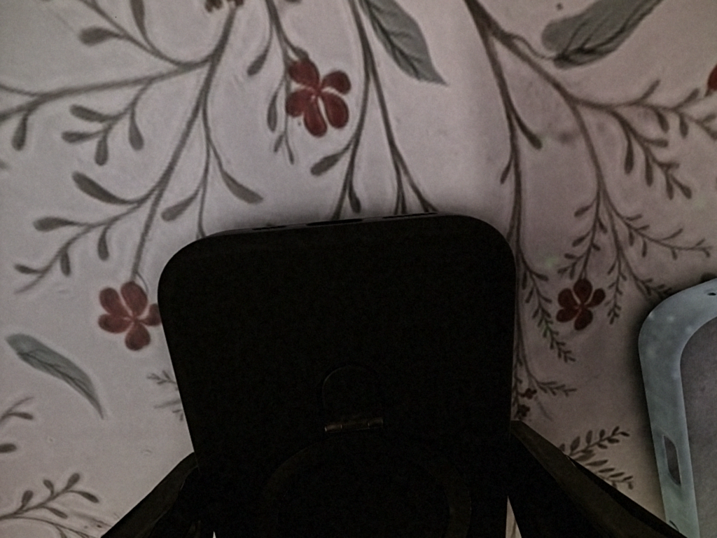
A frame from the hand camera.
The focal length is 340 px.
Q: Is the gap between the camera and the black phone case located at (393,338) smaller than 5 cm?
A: no
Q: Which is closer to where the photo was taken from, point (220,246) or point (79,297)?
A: point (220,246)
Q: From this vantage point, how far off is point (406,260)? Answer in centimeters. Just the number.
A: 6.7
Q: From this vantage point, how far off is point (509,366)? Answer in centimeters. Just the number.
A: 7.5
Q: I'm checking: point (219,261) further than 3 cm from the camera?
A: yes
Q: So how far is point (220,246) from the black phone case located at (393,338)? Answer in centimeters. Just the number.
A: 4.0
